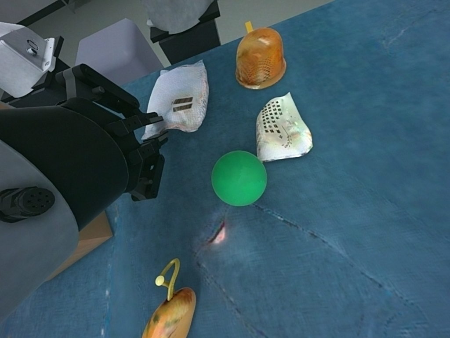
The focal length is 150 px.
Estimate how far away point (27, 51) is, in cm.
40.6
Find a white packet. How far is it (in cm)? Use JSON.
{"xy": [283, 136], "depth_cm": 20.3}
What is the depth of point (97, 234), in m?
0.21
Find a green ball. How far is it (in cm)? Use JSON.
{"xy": [243, 170], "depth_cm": 14.9}
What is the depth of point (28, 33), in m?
0.43
